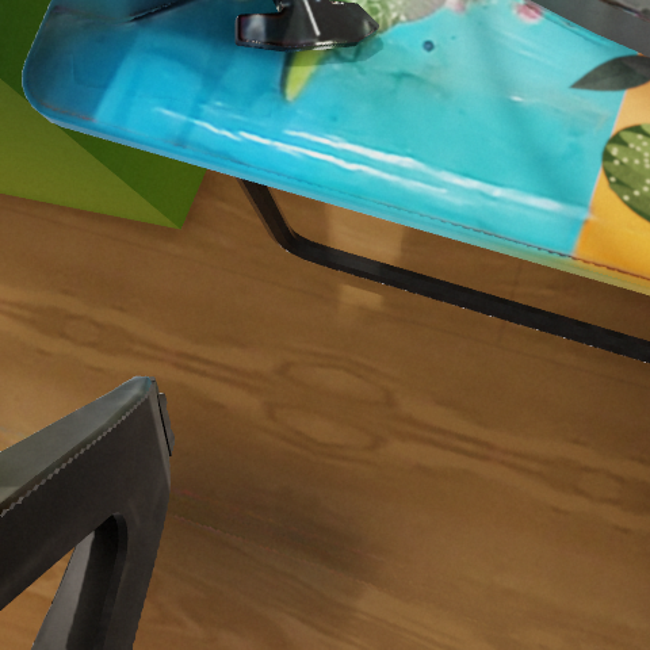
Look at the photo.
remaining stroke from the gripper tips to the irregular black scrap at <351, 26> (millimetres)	229
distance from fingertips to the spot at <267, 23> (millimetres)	244
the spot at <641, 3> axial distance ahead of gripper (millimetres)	219
